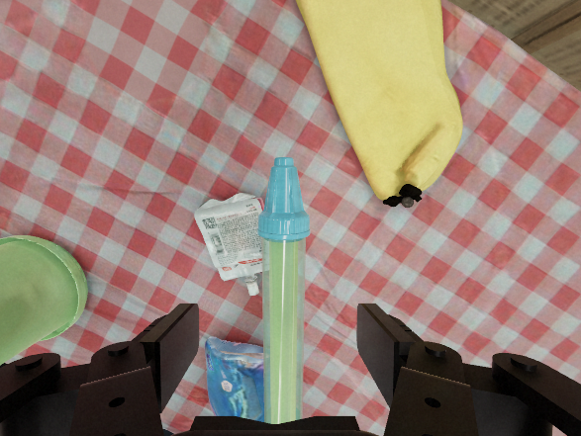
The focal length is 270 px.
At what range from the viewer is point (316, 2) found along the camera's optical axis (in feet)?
0.987

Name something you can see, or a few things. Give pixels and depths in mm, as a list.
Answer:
- yellow cloth (400, 119): 324 mm
- water pump (282, 399): 167 mm

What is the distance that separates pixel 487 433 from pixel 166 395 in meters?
0.087

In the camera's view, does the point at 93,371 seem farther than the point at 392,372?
No

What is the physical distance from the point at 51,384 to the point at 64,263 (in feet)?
1.196

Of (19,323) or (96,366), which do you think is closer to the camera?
(96,366)

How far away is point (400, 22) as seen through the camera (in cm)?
30.7

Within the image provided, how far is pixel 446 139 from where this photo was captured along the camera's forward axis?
1.008 feet

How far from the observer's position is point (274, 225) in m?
0.146

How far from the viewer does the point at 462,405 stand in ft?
0.151

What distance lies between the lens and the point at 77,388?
0.204ft

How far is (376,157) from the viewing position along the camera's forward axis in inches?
13.00

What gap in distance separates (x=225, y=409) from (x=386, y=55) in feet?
1.639

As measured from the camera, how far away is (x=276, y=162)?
0.492ft

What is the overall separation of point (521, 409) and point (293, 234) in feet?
0.341

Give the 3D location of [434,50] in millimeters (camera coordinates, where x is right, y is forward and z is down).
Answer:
(161, 315, -188)

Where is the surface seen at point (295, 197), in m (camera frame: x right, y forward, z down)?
(0.003, 0.151, -0.012)

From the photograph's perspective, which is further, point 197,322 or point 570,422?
point 197,322
